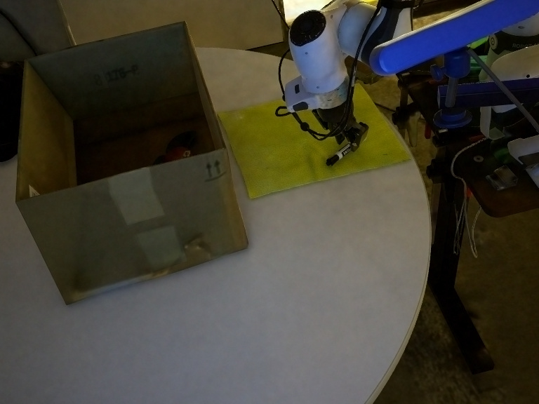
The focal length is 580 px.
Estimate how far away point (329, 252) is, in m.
1.11
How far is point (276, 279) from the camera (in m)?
1.08
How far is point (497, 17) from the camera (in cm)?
55.3
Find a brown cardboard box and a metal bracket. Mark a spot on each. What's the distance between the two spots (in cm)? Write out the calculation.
Brown cardboard box: at (115, 122), depth ≈ 141.1 cm
Metal bracket: at (510, 179), depth ≈ 113.2 cm
Gap in the image plane ≈ 85.8 cm
Depth gap = 141.1 - 113.2 = 27.9 cm
Straight-line distance = sqrt(gap in the image plane^2 + depth gap^2) = sqrt(85.8^2 + 27.9^2) = 90.2 cm
